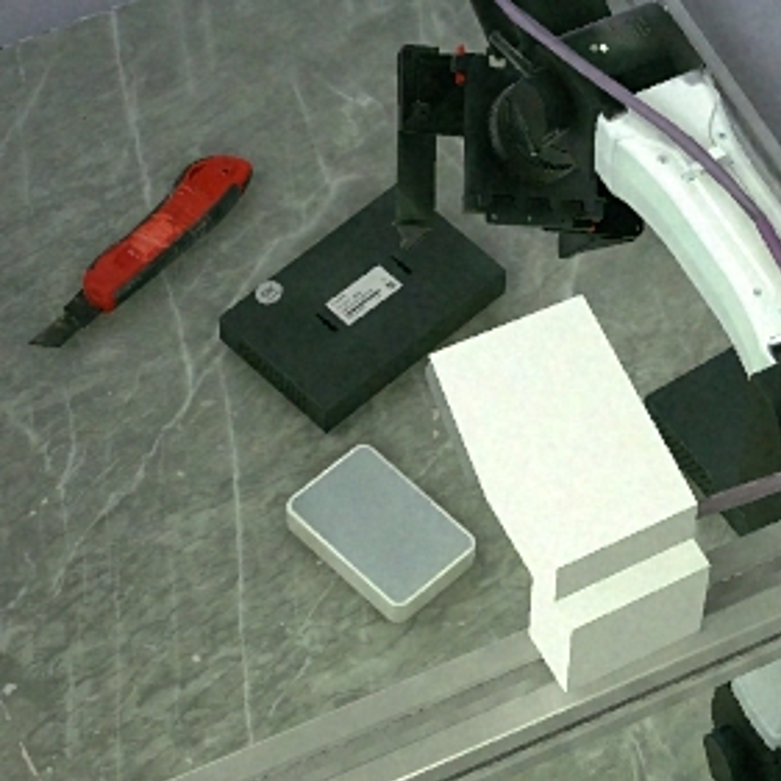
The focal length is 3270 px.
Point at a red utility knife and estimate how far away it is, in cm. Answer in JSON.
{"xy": [143, 248], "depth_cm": 211.0}
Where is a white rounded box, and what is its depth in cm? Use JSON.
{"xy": [362, 529], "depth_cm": 201.2}
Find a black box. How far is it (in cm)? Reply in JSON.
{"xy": [337, 315], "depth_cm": 208.7}
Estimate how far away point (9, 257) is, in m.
2.121
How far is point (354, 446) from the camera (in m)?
2.069
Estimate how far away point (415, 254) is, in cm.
211.6
